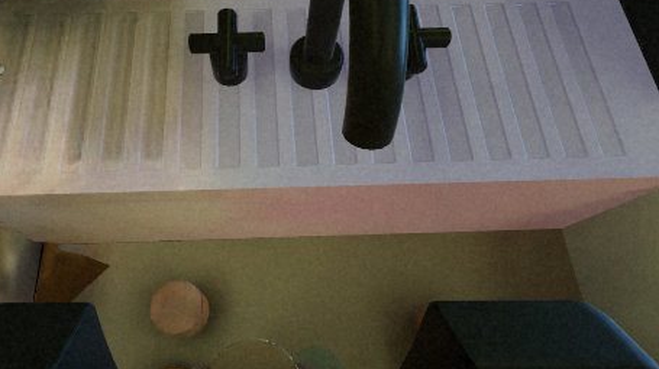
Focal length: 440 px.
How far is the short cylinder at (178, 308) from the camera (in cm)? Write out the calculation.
Physical size ≈ 3.1 cm
Edges: (150, 308), (208, 308)
Size in the image = 208 − 150 = 58 px
Distance from the camera = focal length × physical size / size in the image = 440 × 3.1 / 58 = 23.5 cm
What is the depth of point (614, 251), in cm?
24.2
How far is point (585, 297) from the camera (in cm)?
26.5
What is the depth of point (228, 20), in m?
0.197
